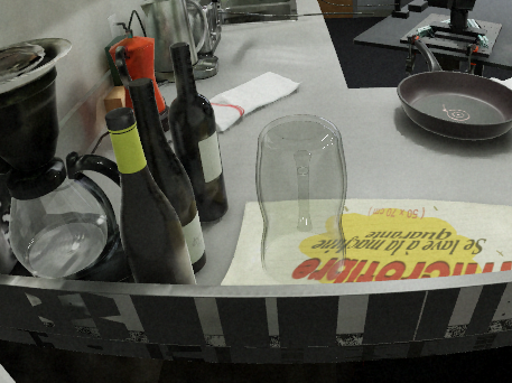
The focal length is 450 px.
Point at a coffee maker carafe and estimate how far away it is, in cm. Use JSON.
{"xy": [43, 242], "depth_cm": 56.2}
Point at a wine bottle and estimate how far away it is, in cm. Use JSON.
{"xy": [195, 139], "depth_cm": 66.7}
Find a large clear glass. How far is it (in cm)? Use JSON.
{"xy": [285, 201], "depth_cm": 52.5}
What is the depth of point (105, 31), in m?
1.18
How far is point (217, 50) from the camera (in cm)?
157.9
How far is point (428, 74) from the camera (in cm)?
108.2
